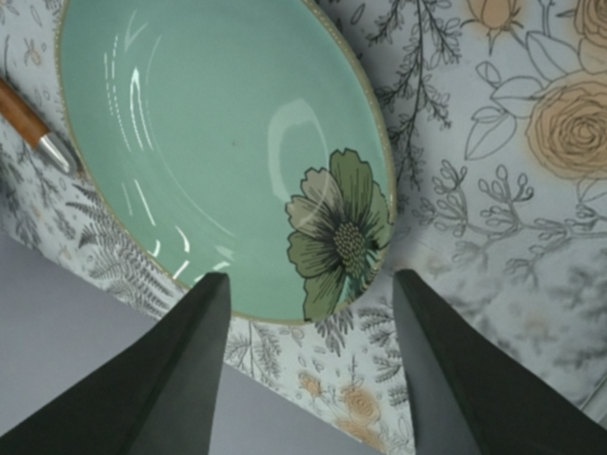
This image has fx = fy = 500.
**In this photo, does the light green plate at <212, 148> lie less than 0.47 meters from the point the shot was taken from?
a: No b: Yes**
b

**Tell me how far into the scene the point at <90, 242> sits, measured from the camera.
a: 0.580 meters b: 0.407 meters**
b

**Is the point at <12, 194> farther from the camera than the point at <278, 25>?
a: No b: Yes**
b

**Distance of the point at <18, 393> from the lens?
a: 0.417 meters b: 1.389 meters c: 0.761 meters**
a

**Which object, the point at <433, 350> or the point at <38, 28>, has more distance to the camera?
a: the point at <38, 28> b: the point at <433, 350>**
a

**What's the length of the vector from the light green plate at <212, 148> to the point at <38, 28>?
a: 0.076 meters b: 0.259 meters c: 0.140 meters d: 0.478 meters**
c

